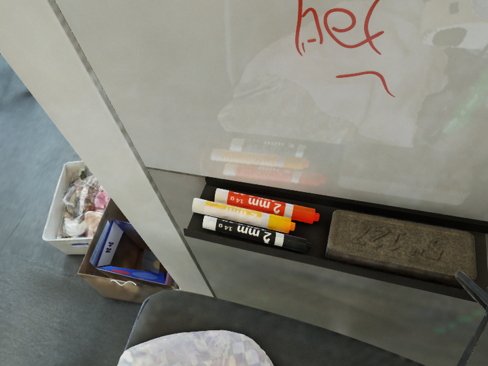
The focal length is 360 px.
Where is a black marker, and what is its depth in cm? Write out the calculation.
Position in the image: (234, 230)
Edges: (203, 221), (310, 247)
Apparent size = √((310 − 203)² + (247 − 221)²) = 110 px
Actual size ≈ 12.2 cm
Depth = focal length × actual size / apparent size = 360 × 12.2 / 110 = 39.9 cm
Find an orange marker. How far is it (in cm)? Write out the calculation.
Position in the image: (207, 205)
Edges: (192, 204), (268, 221)
Apparent size = √((268 − 192)² + (221 − 204)²) = 78 px
Actual size ≈ 9.3 cm
Depth = focal length × actual size / apparent size = 360 × 9.3 / 78 = 42.9 cm
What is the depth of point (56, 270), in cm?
148.6
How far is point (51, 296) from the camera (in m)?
1.426
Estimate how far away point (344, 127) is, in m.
0.316
